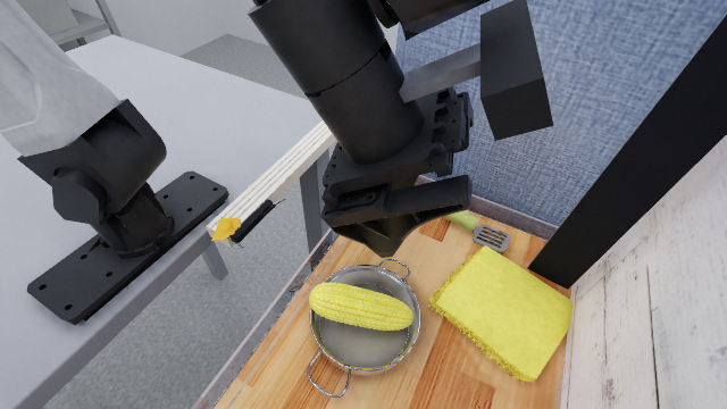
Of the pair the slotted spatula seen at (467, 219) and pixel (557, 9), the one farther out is the slotted spatula seen at (467, 219).
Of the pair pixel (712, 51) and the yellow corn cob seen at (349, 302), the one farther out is the yellow corn cob seen at (349, 302).
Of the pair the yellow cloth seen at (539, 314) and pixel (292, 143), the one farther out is pixel (292, 143).
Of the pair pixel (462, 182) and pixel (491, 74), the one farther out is pixel (462, 182).
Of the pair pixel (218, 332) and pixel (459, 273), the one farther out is pixel (218, 332).
